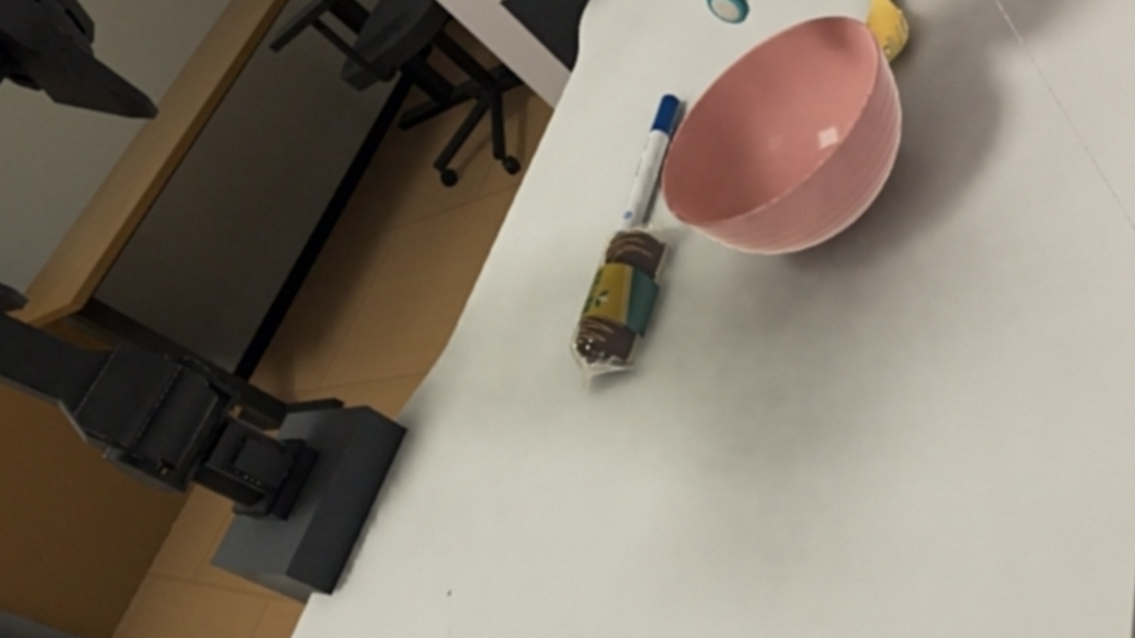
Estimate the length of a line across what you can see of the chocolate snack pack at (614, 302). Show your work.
True span ≈ 4.4 cm
Edges: (588, 294), (651, 314)
Apparent span = sqrt((651 - 588)^2 + (314 - 294)^2) = 66 px
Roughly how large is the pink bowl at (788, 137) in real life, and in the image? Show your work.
True span ≈ 14.2 cm
Edges: (708, 236), (878, 45)
Apparent span = sqrt((878 - 708)^2 + (236 - 45)^2) = 256 px
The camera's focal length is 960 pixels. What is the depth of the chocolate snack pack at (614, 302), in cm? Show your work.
Distance from the camera = focal length * true span / apparent span = 960 * 4.4 / 66 = 64.0 cm
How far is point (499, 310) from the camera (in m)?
0.789
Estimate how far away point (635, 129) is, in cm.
80.2
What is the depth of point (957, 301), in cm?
47.7
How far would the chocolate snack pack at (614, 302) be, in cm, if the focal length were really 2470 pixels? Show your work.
Distance from the camera = focal length * true span / apparent span = 2470 * 4.4 / 66 = 164.7 cm
